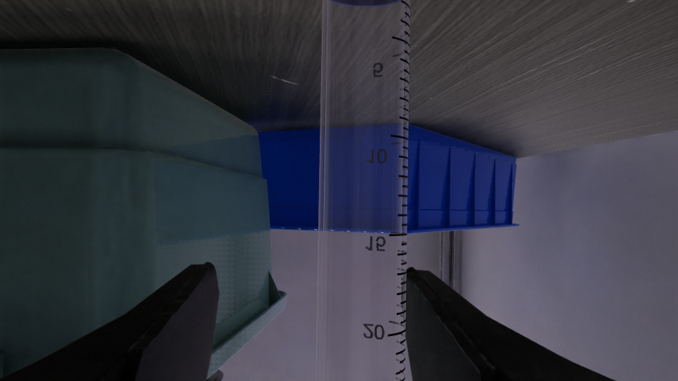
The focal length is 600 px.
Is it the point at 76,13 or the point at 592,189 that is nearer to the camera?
the point at 76,13

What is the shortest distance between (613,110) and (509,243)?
0.499 meters

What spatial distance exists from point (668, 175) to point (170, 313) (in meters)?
0.552

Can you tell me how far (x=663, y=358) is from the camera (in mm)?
548

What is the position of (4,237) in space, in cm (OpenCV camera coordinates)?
(-12.8, 1.8, 22.8)

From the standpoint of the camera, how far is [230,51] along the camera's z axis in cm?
26.0

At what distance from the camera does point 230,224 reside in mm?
351

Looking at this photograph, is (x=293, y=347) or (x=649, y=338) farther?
(x=293, y=347)

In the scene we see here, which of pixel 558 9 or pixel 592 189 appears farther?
pixel 592 189

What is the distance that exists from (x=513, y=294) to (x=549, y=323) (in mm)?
103

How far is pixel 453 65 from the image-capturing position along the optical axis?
10.96 inches

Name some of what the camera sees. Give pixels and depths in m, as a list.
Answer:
- clear graduated cylinder [371, 30]: 0.125 m

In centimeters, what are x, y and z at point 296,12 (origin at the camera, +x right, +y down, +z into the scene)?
(-1.5, -6.2, 20.6)

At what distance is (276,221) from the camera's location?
520 mm

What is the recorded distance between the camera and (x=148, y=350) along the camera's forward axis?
0.308ft

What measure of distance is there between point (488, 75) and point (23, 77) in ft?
0.687

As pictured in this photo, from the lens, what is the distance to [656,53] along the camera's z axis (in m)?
0.252

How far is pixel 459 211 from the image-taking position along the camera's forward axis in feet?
1.867
